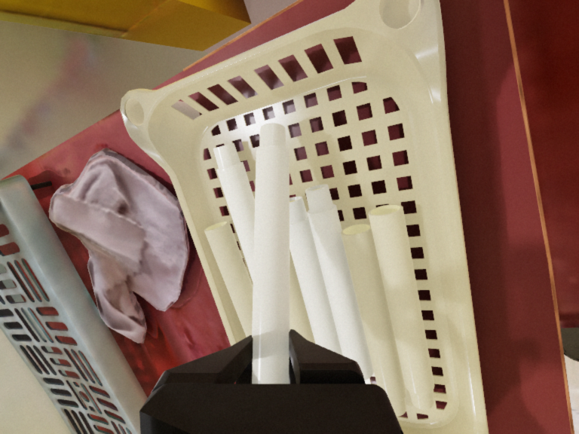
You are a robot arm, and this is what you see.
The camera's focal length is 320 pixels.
What's the hand-relative offset to the grey shoe rack at column 32, row 238, in meters? Answer in JSON. Count left and up and forward as positive.

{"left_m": 0.253, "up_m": 0.020, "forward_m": 0.160}

To aim at the mauve cloth at column 120, row 202, where should the TCP go, across and up or down, in meters? Answer in JSON. Use signs: + is left and up.

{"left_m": 0.148, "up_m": 0.060}

Determine the axial distance between the fingertips and the mauve cloth at column 120, row 202. Measure in meters. Answer in JSON.

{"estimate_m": 0.136}

